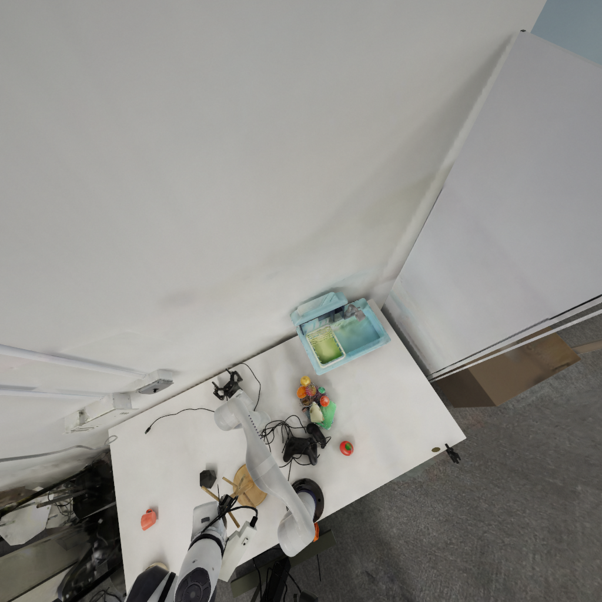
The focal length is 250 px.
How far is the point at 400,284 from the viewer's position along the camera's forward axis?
1231mm

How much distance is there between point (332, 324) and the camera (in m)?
1.294

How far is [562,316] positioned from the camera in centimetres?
63.5

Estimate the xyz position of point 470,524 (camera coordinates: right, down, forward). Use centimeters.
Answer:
(103.5, 136.1, 154.7)

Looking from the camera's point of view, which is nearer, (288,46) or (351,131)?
(288,46)

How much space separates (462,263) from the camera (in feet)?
2.775

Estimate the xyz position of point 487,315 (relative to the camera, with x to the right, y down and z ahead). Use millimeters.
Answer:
(616, 48, 839)

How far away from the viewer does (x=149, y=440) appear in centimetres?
126.6

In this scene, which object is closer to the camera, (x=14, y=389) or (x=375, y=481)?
(x=14, y=389)

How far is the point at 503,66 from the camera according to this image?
0.544 meters

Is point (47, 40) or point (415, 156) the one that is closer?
point (47, 40)

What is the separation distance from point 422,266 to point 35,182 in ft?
3.608

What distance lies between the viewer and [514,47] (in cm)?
51.6

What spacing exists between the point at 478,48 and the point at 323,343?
1094mm

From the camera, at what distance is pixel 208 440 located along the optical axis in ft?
4.043

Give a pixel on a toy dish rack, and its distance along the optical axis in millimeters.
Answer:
(328,344), 1289 millimeters

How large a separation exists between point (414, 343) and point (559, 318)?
0.710m

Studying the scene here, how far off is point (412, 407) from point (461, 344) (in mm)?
385
